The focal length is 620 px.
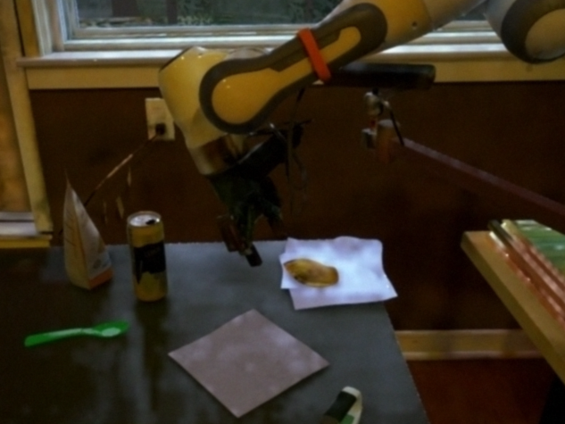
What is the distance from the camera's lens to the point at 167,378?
0.84 metres

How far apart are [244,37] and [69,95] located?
1.617 ft

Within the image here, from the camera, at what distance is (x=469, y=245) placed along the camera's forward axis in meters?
1.13

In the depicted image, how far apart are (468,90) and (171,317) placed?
108.8 cm

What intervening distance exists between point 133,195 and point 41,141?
29.1 centimetres

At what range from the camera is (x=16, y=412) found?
2.523ft

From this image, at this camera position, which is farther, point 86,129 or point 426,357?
point 426,357

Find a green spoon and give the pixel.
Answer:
(111, 331)

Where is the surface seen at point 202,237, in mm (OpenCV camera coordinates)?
(-240, 77, 1821)

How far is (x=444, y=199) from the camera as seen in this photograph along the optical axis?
1.81 meters

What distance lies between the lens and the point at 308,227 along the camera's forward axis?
1.83 metres

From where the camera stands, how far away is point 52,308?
979 mm

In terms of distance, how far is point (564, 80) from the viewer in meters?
1.68

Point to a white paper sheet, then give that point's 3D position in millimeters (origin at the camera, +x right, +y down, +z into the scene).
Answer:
(353, 287), at (117, 127, 1036)

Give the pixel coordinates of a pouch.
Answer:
(88, 248)

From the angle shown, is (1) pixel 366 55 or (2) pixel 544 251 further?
(2) pixel 544 251

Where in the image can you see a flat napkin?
[226,361]

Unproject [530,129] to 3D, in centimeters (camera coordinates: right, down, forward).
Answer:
(67.2, -22.2, 173.7)

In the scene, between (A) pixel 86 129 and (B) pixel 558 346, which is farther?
(A) pixel 86 129

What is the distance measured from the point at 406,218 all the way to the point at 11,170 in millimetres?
1148

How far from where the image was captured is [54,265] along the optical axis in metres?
1.10
